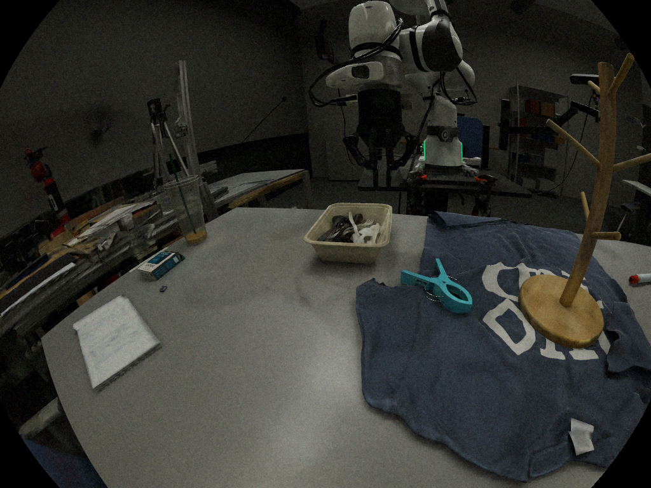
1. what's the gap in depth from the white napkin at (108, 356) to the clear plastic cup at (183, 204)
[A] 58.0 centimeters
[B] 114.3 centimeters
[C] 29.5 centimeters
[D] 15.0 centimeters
[C]
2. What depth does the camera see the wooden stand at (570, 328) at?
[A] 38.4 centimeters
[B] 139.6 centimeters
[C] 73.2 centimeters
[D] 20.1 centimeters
[D]
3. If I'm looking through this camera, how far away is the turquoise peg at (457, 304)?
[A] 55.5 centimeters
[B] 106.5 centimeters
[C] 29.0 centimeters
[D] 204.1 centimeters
[C]
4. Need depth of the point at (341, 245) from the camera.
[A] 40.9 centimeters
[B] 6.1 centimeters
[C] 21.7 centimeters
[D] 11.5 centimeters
[A]
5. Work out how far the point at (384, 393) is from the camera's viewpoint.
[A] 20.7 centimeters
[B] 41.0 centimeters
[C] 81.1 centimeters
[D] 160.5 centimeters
[A]
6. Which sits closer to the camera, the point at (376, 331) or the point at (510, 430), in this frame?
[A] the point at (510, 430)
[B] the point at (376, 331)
[A]
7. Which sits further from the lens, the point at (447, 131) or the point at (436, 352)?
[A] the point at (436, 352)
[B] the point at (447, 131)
[B]
